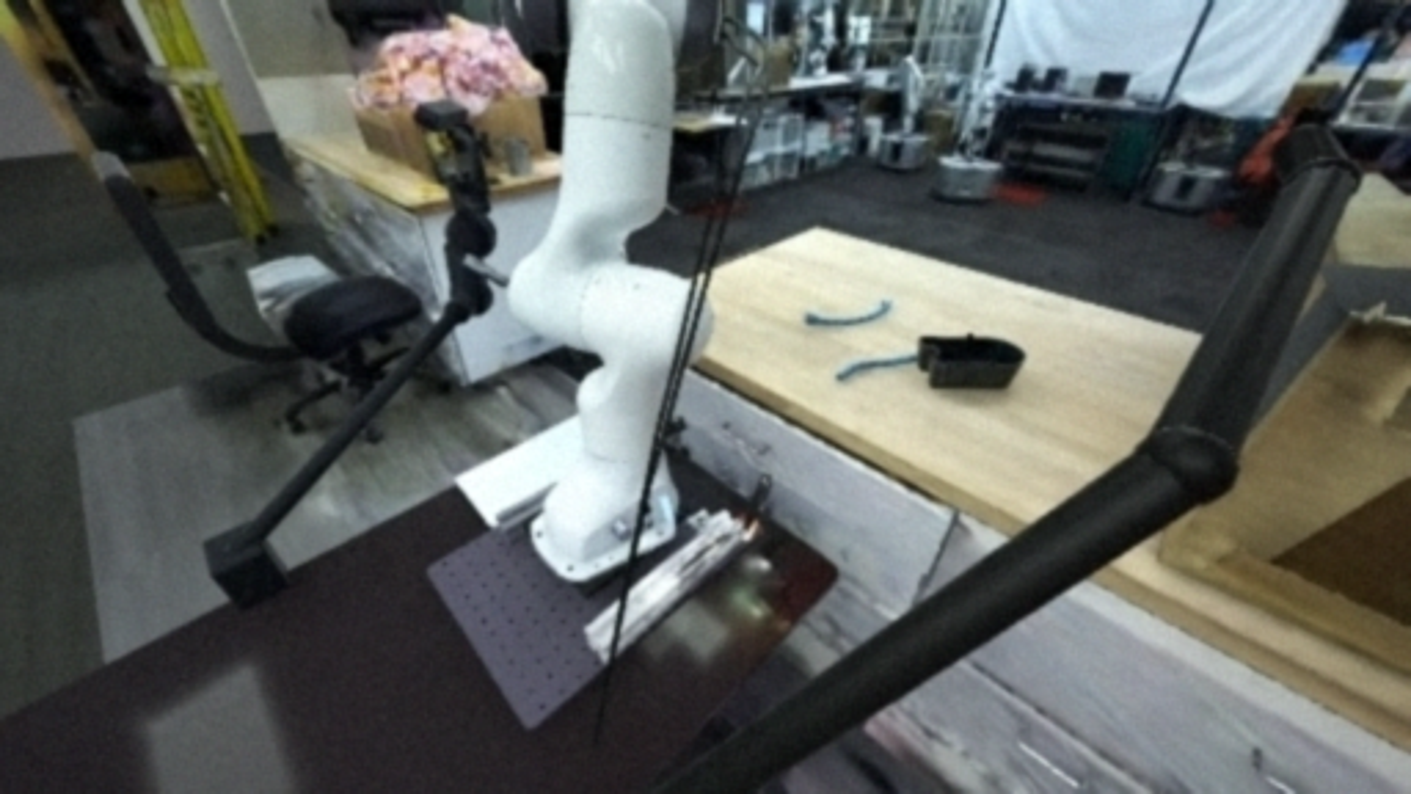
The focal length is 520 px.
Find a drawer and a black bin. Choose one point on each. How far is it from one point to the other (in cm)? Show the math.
Drawer: pixel (795, 461), depth ≈ 96.2 cm
Black bin: pixel (998, 368), depth ≈ 91.1 cm
Gap in the image plane ≈ 38.5 cm
Depth gap = 96.2 - 91.1 = 5.1 cm
Total distance = sqrt(gap in the image plane^2 + depth gap^2) = sqrt(38.5^2 + 5.1^2) = 38.8 cm
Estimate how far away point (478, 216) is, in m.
0.916
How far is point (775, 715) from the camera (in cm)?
26.5
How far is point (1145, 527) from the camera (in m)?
0.201
